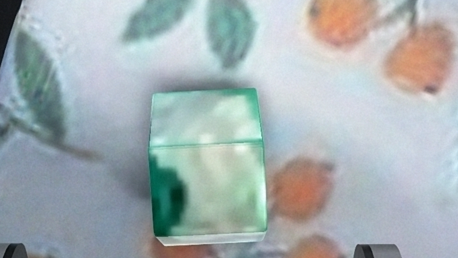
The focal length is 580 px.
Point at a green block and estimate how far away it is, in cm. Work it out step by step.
Pixel: (239, 101)
Endpoints: (152, 103), (258, 97)
Size in pixels = √((258 - 152)² + (103 - 97)²) = 106 px
Physical size ≈ 3.1 cm
Depth = focal length · physical size / size in pixels = 580 · 3.1 / 106 = 17.0 cm
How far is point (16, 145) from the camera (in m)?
0.198
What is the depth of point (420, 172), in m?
0.196
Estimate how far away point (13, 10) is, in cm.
54.0
